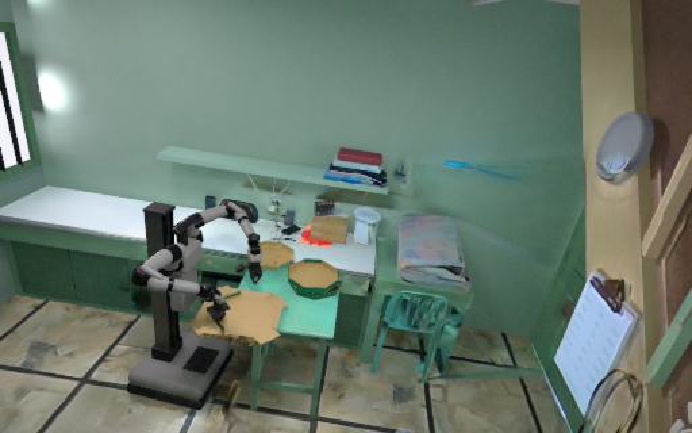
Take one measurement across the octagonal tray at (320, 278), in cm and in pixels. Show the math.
Physical span ≈ 32.6 cm
Opposite edges: (288, 276), (339, 276)
Apparent span = 339 − 288 = 51 px
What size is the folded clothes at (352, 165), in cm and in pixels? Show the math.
Physical span ≈ 37.8 cm
Opposite edges: (331, 163), (384, 170)
Apparent span = √((384 − 331)² + (170 − 163)²) = 53 px
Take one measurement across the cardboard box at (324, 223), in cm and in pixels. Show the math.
Physical span ≈ 26.0 cm
Opposite edges: (312, 221), (347, 227)
Apparent span = √((347 − 312)² + (227 − 221)²) = 36 px
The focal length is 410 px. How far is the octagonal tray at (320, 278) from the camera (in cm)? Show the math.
Distance = focal length × physical span / apparent span = 410 × 32.6 / 51 = 262.1 cm
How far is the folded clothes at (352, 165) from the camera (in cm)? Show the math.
Distance = focal length × physical span / apparent span = 410 × 37.8 / 53 = 292.4 cm
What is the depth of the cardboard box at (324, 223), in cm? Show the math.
Distance = focal length × physical span / apparent span = 410 × 26.0 / 36 = 296.1 cm
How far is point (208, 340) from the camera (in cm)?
279.9
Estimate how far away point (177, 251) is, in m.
2.09
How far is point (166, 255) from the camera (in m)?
2.03
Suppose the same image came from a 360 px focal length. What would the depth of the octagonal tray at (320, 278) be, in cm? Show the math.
Distance = focal length × physical span / apparent span = 360 × 32.6 / 51 = 230.1 cm
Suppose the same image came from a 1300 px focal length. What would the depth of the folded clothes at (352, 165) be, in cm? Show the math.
Distance = focal length × physical span / apparent span = 1300 × 37.8 / 53 = 927.2 cm
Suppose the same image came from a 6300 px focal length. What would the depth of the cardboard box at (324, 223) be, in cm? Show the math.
Distance = focal length × physical span / apparent span = 6300 × 26.0 / 36 = 4550.0 cm
